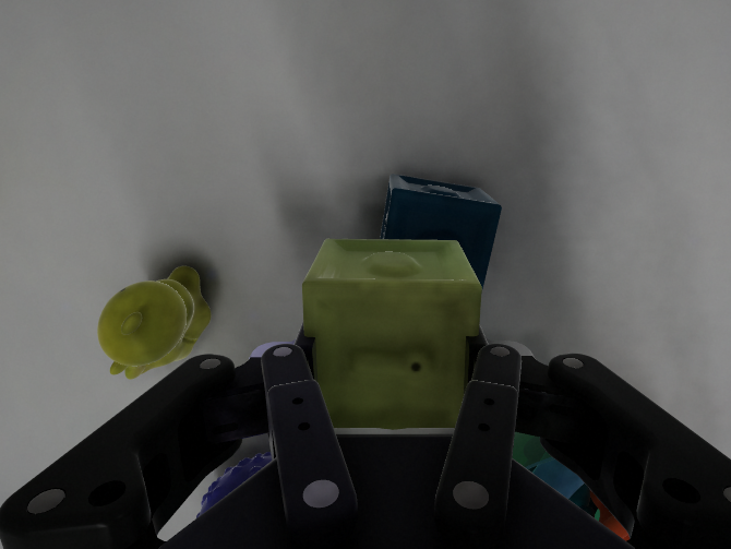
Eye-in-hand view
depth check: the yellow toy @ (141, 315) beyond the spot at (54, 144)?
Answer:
nope
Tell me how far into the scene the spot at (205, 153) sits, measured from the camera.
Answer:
Estimated at 11.0 inches.
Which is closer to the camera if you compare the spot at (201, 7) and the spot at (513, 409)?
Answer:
The spot at (513, 409), by the look of it.
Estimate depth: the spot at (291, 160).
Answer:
About 11.0 inches from the camera.
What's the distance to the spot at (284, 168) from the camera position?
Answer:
The depth is 11.1 inches.
